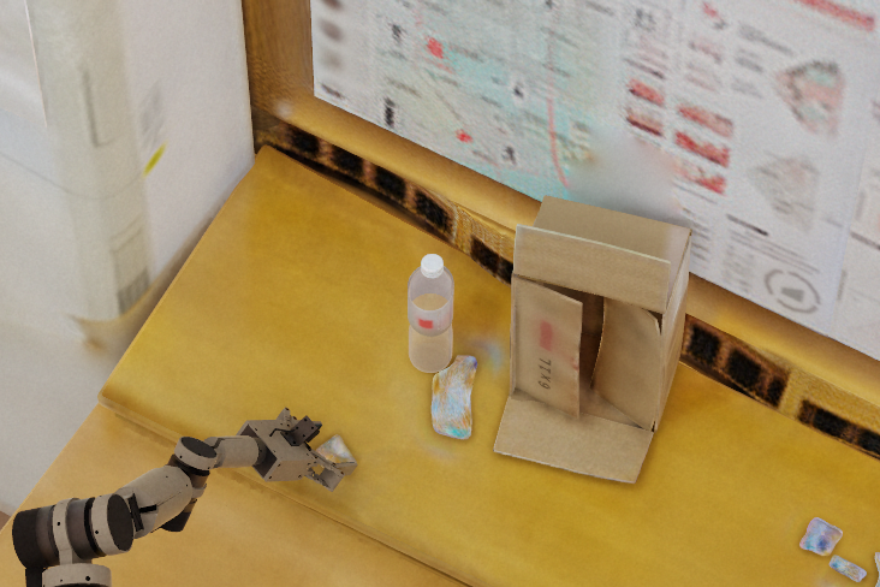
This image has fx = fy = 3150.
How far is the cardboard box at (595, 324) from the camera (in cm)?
456.5
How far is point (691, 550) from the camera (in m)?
4.394
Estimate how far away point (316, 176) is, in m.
4.732
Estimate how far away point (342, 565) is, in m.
4.461
